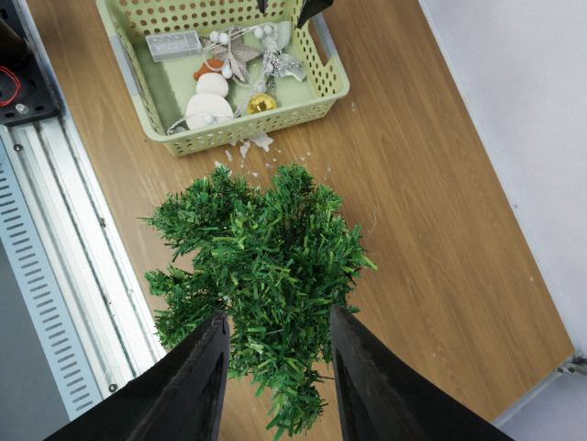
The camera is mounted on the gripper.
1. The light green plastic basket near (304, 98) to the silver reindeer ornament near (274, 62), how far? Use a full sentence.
The 3D distance between the light green plastic basket near (304, 98) and the silver reindeer ornament near (274, 62) comes to 77 mm.
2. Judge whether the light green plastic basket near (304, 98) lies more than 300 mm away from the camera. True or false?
True
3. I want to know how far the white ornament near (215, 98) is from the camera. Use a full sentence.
In this image, the depth of the white ornament near (215, 98) is roughly 382 mm.
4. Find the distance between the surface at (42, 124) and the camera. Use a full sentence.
The z-distance from the camera to the surface at (42, 124) is 359 mm.
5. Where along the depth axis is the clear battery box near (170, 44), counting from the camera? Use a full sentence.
The clear battery box near (170, 44) is at a depth of 392 mm.
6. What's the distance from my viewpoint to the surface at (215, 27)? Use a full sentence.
The camera sees the surface at (215, 27) at a depth of 418 mm.
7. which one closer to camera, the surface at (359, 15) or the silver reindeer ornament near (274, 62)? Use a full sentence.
Between the surface at (359, 15) and the silver reindeer ornament near (274, 62), the one that comes first in depth is the silver reindeer ornament near (274, 62).
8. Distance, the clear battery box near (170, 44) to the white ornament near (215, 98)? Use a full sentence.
The 3D distance between the clear battery box near (170, 44) and the white ornament near (215, 98) comes to 116 mm.
